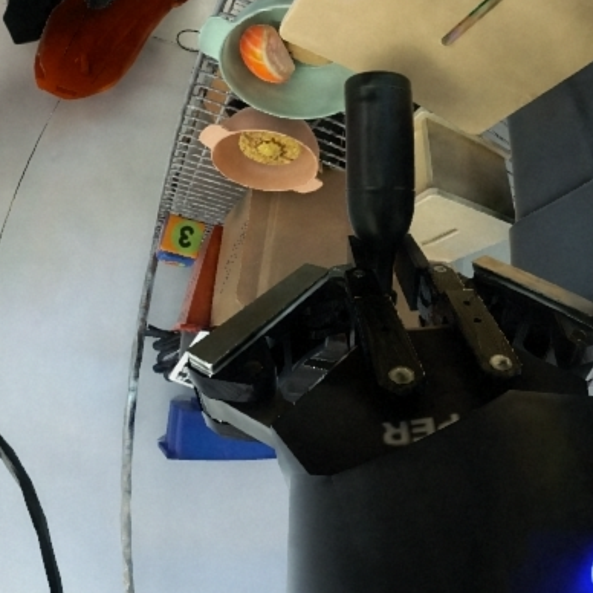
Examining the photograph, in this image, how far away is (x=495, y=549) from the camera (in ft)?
0.096

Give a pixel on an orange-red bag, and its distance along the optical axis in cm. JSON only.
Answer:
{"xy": [78, 46], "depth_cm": 59.6}

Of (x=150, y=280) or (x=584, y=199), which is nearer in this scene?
(x=584, y=199)

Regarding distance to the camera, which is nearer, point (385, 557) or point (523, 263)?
point (385, 557)

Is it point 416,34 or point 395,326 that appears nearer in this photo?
point 395,326

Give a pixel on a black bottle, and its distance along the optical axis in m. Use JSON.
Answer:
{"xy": [367, 129], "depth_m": 0.136}

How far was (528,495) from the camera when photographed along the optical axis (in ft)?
0.106

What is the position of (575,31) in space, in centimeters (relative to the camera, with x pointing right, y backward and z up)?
(14.0, -10.0, 12.4)

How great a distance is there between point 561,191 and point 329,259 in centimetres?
30.2

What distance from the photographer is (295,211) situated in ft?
1.461

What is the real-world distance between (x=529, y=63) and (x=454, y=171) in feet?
0.610

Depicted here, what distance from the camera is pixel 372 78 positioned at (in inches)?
5.06

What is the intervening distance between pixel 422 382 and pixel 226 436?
0.190ft

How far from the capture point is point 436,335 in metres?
0.099

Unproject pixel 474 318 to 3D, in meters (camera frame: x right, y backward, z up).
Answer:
(0.050, -0.092, -0.008)

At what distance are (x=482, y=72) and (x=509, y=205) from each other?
24.1 centimetres

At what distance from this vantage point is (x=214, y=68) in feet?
2.987

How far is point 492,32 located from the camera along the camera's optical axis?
0.118 metres

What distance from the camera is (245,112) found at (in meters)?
0.315
